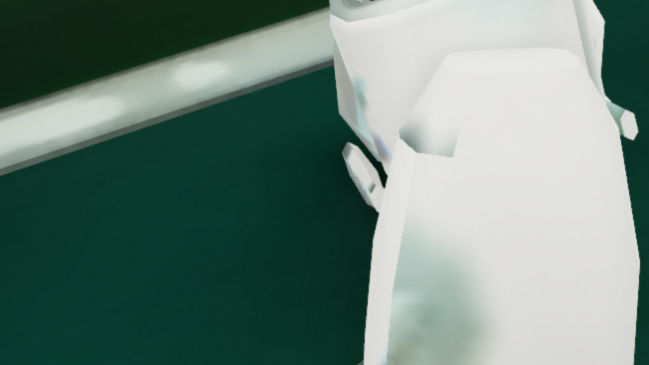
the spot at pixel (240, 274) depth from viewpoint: 13.0 inches.
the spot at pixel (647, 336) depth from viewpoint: 11.8 inches.
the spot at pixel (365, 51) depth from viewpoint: 8.4 inches.
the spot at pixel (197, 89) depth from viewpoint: 16.1 inches.
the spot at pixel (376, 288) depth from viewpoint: 8.4 inches.
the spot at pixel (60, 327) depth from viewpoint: 12.5 inches.
